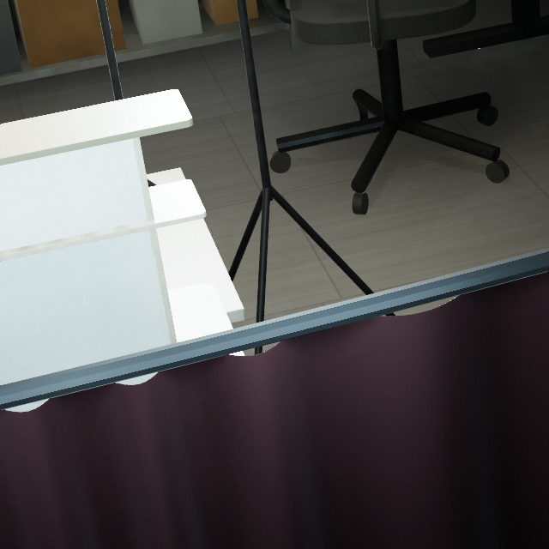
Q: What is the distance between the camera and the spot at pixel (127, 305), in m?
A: roughly 2.22 m
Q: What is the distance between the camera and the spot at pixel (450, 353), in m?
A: roughly 1.48 m
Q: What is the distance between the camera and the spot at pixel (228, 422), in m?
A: roughly 1.47 m
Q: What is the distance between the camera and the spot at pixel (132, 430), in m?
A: roughly 1.43 m
